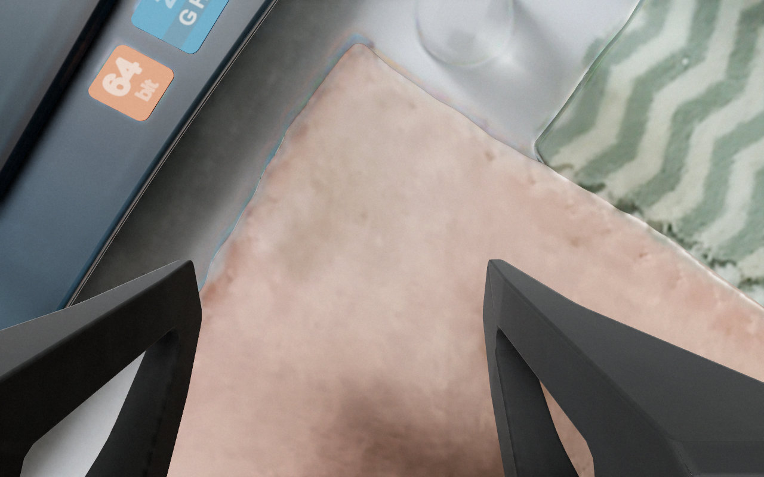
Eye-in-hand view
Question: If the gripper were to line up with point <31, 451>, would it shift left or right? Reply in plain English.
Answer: Left for point <31, 451>.

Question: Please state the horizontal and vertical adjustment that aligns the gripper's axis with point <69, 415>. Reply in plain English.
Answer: Aligning the claw with point <69, 415> in the gripper frame takes 3.4 inches to the left and 2.9 inches down.

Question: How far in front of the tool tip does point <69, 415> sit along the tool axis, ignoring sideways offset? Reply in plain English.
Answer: 1.4 inches forward.

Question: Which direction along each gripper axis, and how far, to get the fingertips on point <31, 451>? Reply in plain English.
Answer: The hand-frame displacement from the fingertips to point <31, 451> is 3.9 inches to the left, 3.2 inches down and 1.1 inches forward.

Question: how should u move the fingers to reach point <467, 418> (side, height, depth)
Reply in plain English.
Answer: Move the gripper 1.4 inches to the right, 3.1 inches down and 1.6 inches forward.

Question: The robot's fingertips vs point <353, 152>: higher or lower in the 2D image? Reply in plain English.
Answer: In the 2D image, the robot's fingertips appear lower than point <353, 152>.

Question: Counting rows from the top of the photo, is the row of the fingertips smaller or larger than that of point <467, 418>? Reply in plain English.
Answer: The row number is smaller for the fingertips.

